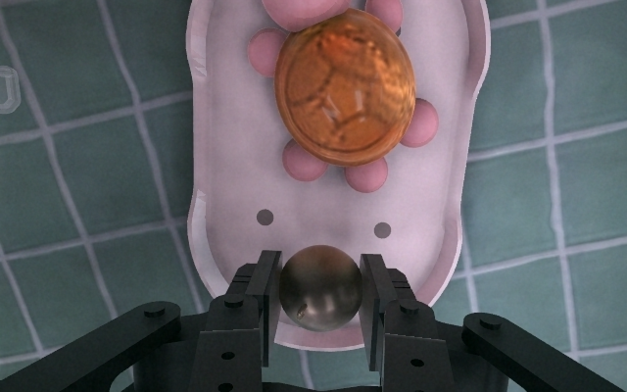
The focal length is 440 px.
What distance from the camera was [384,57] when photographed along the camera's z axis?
0.137 meters

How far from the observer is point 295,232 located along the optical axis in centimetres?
18.1

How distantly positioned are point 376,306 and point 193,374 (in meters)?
0.057

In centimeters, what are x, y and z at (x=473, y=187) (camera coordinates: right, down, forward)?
(6.5, -0.3, 18.0)

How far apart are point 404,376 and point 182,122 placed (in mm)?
134

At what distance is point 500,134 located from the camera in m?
0.174

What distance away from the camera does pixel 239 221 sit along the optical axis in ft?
0.591

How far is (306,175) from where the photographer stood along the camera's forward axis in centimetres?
16.3

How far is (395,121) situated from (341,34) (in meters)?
0.032

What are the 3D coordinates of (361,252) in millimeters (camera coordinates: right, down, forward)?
(20, 23, 182)

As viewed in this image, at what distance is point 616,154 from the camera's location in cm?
17.5

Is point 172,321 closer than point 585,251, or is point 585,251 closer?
point 172,321

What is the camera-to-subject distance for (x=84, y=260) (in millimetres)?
191

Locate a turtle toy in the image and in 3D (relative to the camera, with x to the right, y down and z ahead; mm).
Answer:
(353,73), at (12, -37, 134)

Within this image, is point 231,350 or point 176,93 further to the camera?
point 176,93

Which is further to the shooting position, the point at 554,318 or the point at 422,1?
the point at 554,318

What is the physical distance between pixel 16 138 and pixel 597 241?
0.786 ft

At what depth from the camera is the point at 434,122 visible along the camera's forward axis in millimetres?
158
